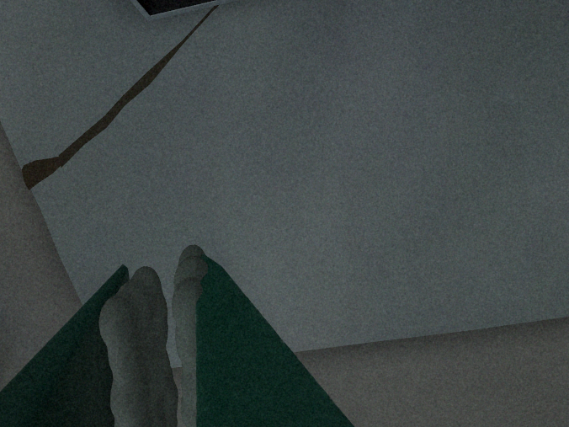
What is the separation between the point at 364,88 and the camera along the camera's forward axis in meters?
0.189

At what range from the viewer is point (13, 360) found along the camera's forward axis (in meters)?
0.260

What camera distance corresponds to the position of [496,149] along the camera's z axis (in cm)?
19.2

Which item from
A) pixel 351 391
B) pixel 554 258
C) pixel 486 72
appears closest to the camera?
pixel 486 72

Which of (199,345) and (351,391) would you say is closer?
(199,345)

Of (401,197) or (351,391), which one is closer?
(401,197)

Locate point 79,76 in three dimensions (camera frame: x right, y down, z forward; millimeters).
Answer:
(-42, -28, 196)

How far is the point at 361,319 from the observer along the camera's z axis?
0.219 metres

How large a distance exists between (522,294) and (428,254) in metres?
0.023

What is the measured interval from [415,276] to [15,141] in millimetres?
92

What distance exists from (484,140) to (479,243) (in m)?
0.025

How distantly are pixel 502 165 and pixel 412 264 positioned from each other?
3.1 centimetres

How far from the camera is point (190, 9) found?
184mm

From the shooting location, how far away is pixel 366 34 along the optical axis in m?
0.183

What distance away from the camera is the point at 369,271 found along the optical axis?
0.695ft

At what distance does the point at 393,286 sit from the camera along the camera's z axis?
213 mm

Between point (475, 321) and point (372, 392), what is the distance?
0.046m

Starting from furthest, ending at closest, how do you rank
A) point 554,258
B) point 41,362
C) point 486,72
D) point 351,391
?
1. point 351,391
2. point 554,258
3. point 486,72
4. point 41,362

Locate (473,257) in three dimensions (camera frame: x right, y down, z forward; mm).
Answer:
(41, 10, 206)

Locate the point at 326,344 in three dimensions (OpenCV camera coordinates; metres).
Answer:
(0.010, 0.031, 0.224)

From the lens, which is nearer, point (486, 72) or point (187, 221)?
point (486, 72)

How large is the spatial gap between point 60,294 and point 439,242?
10.1cm

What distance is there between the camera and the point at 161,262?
0.218m
